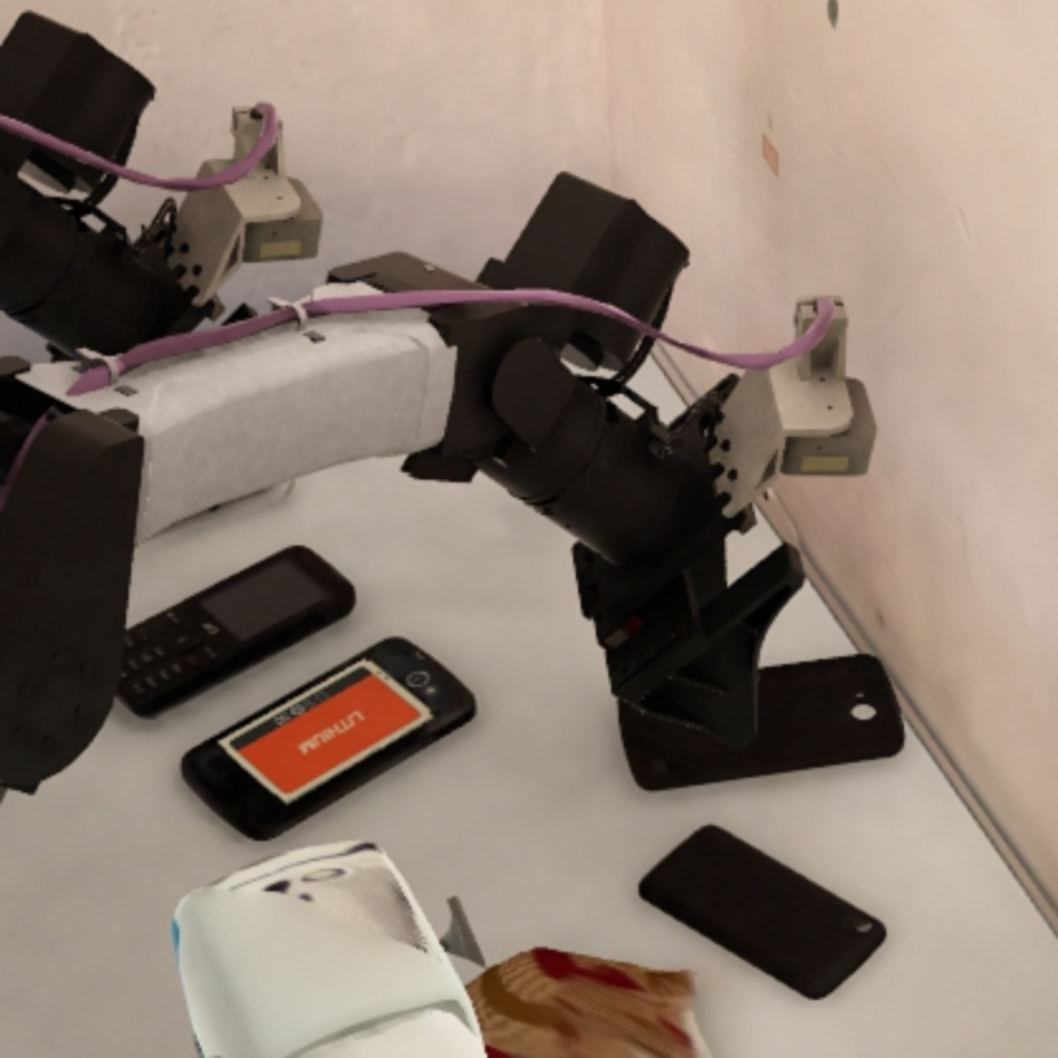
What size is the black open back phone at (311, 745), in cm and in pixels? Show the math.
Real size ≈ 13.3 cm
Endpoints: (209, 807), (444, 666)
Apparent size = sqrt((444 - 209)^2 + (807 - 666)^2) = 274 px
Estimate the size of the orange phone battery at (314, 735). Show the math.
Real size ≈ 8.7 cm
Endpoints: (250, 774), (402, 684)
Apparent size = sqrt((402 - 250)^2 + (774 - 684)^2) = 177 px
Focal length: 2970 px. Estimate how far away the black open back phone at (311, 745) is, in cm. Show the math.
Distance from the camera = focal length * real size / apparent size = 2970 * 13.3 / 274 = 144.2 cm
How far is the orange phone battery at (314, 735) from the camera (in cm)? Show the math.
Distance from the camera = focal length * real size / apparent size = 2970 * 8.7 / 177 = 146.0 cm
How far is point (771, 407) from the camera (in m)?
1.268
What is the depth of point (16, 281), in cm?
138.5
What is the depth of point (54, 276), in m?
1.394
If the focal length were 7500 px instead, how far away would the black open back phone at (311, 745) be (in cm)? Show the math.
Distance from the camera = focal length * real size / apparent size = 7500 * 13.3 / 274 = 364.1 cm
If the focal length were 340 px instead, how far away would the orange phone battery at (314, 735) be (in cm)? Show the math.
Distance from the camera = focal length * real size / apparent size = 340 * 8.7 / 177 = 16.7 cm
